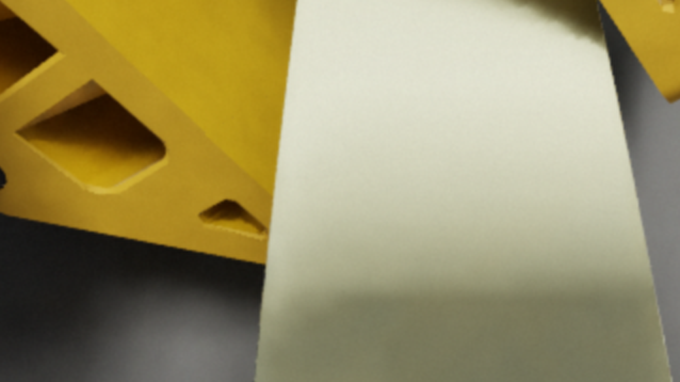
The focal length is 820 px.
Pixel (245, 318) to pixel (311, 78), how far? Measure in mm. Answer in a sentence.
The 3D distance between pixel (245, 318) and pixel (311, 78) comes to 54mm.
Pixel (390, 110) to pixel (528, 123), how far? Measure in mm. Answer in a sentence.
The 3D distance between pixel (390, 110) and pixel (528, 123) comes to 11mm.
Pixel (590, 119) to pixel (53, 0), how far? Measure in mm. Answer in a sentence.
The 3D distance between pixel (590, 119) and pixel (53, 0) comes to 44mm.
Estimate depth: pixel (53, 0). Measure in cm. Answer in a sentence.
The camera is separated from pixel (53, 0) by 7.1cm.
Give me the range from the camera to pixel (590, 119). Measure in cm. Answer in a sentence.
Pixel (590, 119) has a depth from the camera of 6.2cm.
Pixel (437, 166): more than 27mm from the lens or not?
Yes.
